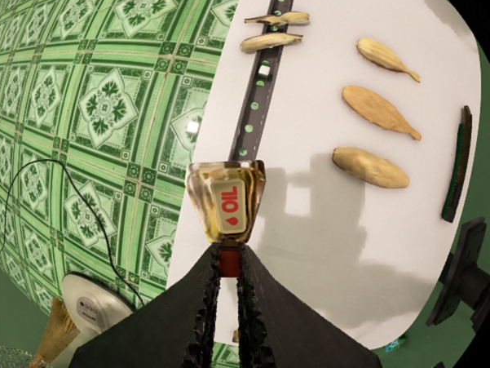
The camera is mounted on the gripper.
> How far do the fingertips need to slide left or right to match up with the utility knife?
29.5 centimeters right
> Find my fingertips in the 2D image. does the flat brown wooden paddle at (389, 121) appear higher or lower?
Higher
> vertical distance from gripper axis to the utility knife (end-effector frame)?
4.0 centimeters up
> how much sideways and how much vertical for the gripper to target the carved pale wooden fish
15.2 centimeters right, then 12.0 centimeters up
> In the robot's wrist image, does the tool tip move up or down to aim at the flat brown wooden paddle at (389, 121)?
Up
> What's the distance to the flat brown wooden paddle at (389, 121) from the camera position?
15.3 centimeters
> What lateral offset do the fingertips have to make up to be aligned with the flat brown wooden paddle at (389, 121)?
15.0 centimeters right
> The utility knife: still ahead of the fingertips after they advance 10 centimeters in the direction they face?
No
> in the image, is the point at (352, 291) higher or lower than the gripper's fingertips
Lower
